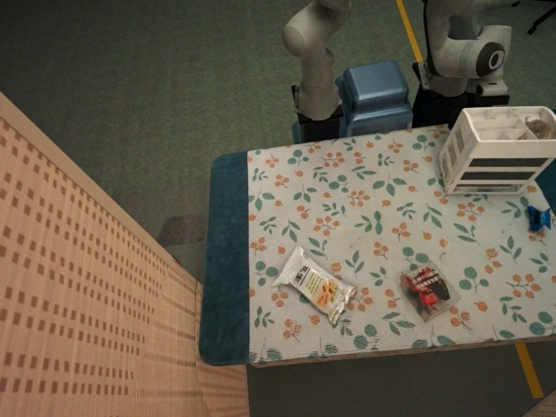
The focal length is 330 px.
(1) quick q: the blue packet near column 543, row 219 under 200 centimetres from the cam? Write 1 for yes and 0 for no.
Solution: 1
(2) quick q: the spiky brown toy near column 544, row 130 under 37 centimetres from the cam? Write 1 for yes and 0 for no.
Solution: 0
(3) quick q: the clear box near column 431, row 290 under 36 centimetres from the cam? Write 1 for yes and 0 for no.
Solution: 0
